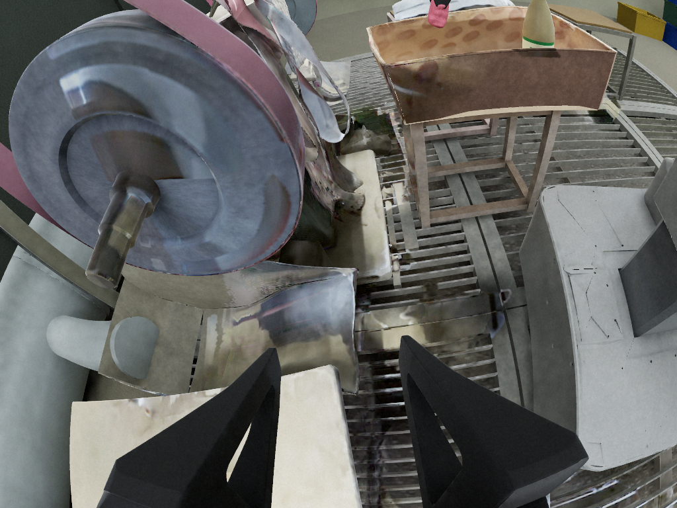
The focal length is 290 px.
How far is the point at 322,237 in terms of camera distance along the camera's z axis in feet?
2.392

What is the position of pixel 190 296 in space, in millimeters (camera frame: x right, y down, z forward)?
(-336, 97, 609)

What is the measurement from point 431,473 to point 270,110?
0.203 meters

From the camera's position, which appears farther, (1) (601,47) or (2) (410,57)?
(2) (410,57)

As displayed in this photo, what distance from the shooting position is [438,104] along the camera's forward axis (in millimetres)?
448

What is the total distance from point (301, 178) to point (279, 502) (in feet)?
0.993

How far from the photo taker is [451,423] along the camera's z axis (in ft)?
0.189

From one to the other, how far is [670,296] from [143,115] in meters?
0.585

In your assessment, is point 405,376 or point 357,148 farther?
point 357,148

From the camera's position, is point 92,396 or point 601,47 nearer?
point 601,47

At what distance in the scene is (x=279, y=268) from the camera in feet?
1.717

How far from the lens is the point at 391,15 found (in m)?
0.772

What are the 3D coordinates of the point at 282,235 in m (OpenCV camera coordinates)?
(-0.055, -0.019, 0.288)

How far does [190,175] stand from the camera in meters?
0.224

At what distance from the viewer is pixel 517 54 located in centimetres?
34.0

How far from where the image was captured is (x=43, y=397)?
50.8 cm

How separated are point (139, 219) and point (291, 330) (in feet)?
1.164
